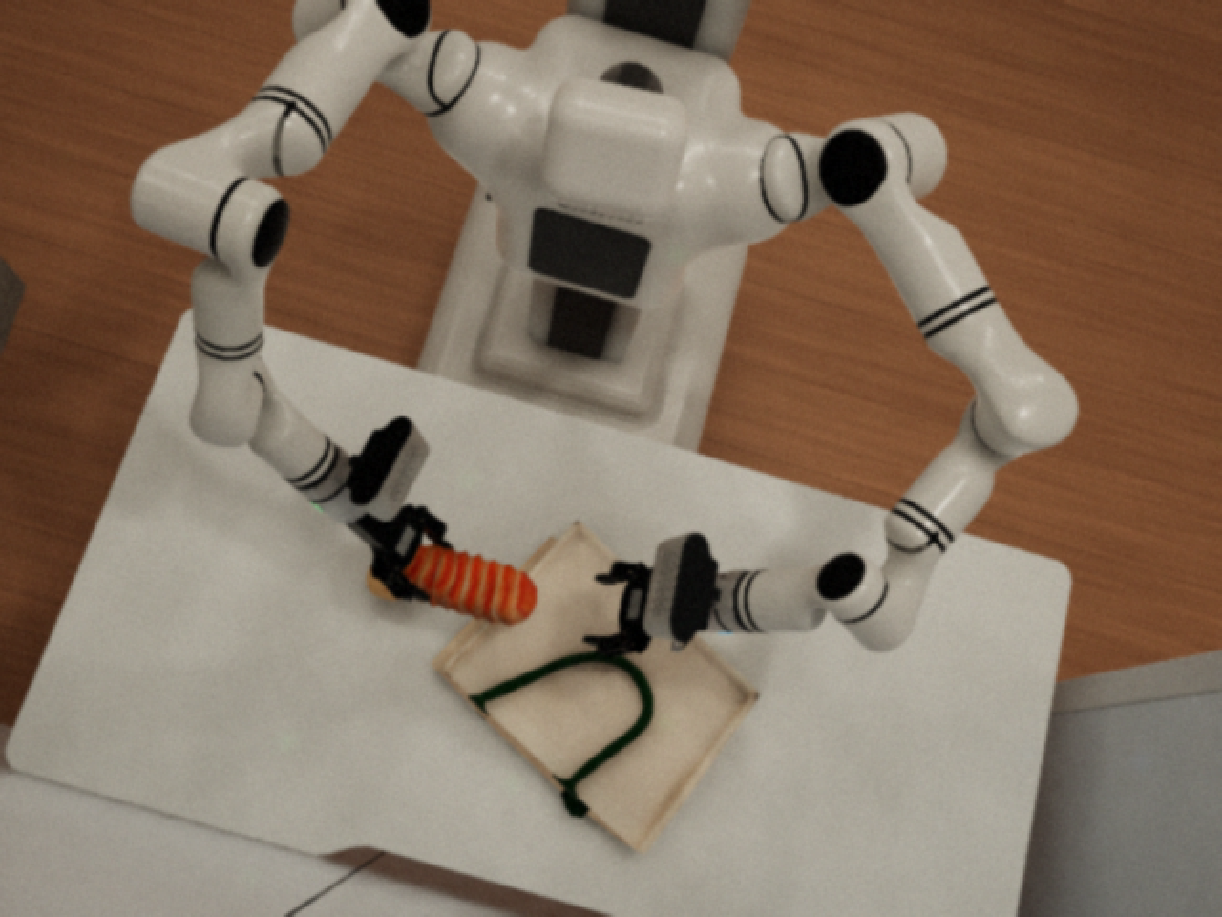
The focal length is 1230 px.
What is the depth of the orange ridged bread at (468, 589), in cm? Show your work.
Physical span ≈ 6.9 cm
Opposite edges: (460, 615), (479, 554)
Span in pixels = √((479 - 460)² + (615 - 554)²) = 64 px
Distance = focal length · physical span / span in pixels = 1230 · 6.9 / 64 = 132.6 cm
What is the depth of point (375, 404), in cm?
155.9
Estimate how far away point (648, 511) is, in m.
1.562
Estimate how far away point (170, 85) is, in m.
2.451
